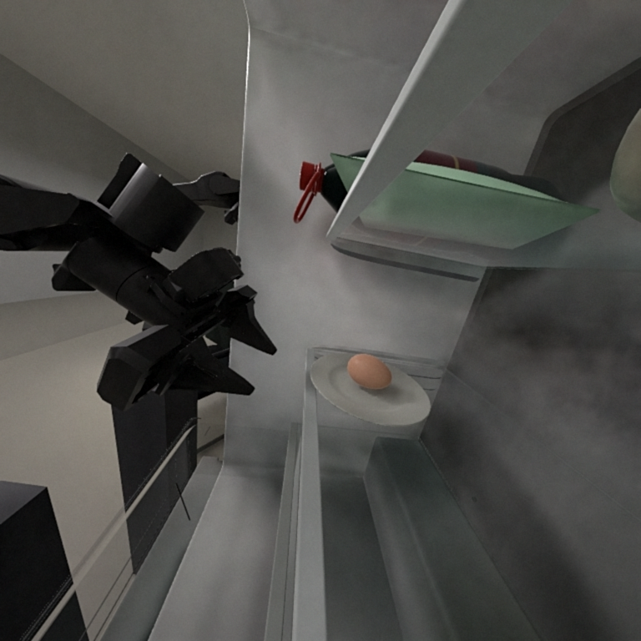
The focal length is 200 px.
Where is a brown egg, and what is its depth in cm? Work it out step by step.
Position in the image: (365, 372)
Edges: (362, 386), (376, 358)
Size in pixels = √((376 − 362)² + (386 − 358)²) = 31 px
Actual size ≈ 4.1 cm
Distance = focal length × actual size / size in pixels = 200 × 4.1 / 31 = 26.5 cm
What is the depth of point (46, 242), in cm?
16.5
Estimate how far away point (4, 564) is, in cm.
25.4
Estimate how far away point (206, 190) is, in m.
0.413
